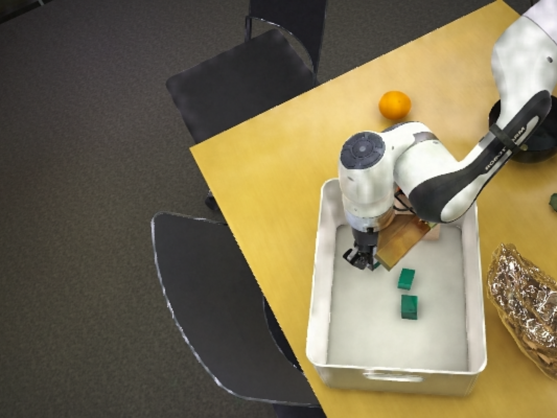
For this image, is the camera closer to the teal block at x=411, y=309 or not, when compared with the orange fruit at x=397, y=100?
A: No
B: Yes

B

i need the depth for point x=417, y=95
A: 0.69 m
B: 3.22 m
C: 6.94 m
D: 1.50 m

D

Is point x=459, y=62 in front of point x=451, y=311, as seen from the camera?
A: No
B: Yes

A

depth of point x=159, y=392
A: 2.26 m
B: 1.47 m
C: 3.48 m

A

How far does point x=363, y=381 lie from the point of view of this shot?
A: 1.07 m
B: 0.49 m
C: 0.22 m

A

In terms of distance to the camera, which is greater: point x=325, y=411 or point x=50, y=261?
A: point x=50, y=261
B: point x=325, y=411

A

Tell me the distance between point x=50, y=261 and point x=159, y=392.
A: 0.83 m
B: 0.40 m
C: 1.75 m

A

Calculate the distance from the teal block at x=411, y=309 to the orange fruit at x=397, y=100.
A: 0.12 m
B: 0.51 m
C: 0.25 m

B

